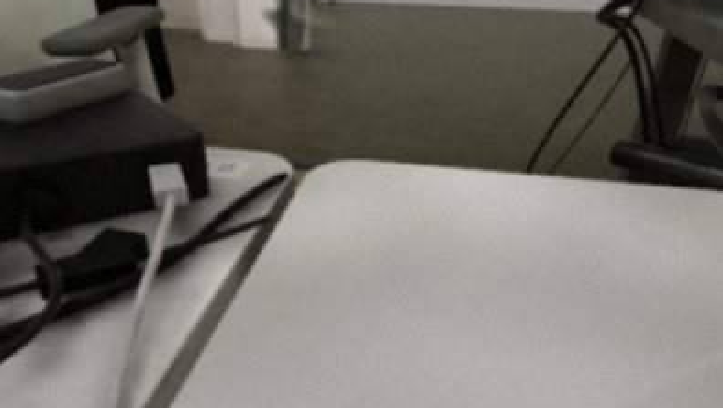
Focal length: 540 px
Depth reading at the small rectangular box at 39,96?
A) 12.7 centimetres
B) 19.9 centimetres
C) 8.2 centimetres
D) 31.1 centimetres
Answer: D
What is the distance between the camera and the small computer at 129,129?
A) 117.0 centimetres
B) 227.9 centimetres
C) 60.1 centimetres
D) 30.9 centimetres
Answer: D
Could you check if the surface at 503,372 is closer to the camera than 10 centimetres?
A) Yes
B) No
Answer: B
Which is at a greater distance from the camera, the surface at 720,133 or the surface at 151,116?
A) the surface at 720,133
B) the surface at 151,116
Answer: A
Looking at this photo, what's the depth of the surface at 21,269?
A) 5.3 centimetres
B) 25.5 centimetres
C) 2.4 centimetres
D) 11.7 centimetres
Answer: B
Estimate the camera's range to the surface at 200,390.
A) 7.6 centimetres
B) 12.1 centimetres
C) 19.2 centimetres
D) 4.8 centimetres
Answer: C
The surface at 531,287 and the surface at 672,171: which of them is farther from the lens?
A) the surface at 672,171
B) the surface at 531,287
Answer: A
